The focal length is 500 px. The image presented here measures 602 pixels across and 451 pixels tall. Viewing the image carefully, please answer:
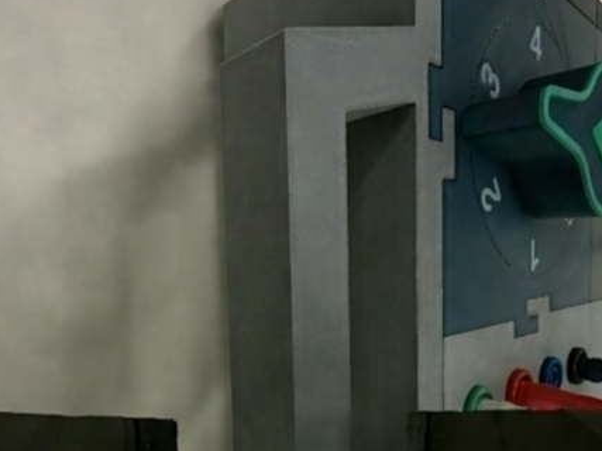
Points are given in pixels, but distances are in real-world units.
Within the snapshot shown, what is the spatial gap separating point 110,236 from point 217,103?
5.9cm

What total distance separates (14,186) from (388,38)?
3.98 inches

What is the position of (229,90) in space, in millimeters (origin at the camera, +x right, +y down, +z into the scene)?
(-13, -25, 102)

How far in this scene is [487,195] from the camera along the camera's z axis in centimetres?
13.2

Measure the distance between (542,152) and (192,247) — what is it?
0.109m

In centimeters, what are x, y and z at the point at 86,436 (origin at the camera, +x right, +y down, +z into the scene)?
(-3.2, 3.1, 7.3)

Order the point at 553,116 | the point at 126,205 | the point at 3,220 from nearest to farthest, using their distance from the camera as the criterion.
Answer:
the point at 553,116 → the point at 3,220 → the point at 126,205

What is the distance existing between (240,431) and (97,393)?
0.225 ft

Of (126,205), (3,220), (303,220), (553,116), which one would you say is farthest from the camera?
(126,205)

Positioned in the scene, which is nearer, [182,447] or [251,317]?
[251,317]

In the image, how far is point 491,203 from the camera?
13.4 cm

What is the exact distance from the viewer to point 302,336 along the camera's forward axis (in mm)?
88

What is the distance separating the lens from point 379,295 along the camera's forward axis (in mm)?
119

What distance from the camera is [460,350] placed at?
0.398 feet

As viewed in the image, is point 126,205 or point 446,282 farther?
point 126,205

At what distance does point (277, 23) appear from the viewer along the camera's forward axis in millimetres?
151

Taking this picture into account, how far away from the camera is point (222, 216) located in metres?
0.180

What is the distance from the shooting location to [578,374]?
166mm

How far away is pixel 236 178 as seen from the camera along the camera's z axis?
10.0 centimetres

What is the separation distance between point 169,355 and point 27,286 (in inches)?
1.83

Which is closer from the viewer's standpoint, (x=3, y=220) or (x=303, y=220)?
(x=303, y=220)

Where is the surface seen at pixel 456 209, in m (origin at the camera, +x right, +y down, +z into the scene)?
(0.038, -0.003, 0.122)
